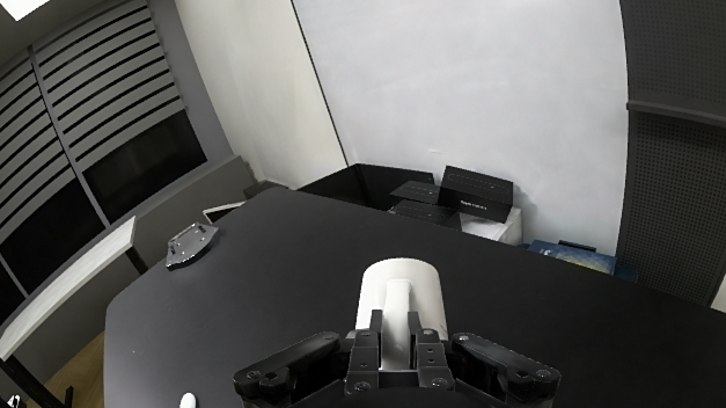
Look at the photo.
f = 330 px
**Question:** Looking at this photo, what's the depth of the white spoon located at (190,401)?
**Answer:** 36.5 centimetres

**Question:** What's the biggest dimension of the black box located at (470,191)?
**Answer:** 19.7 centimetres

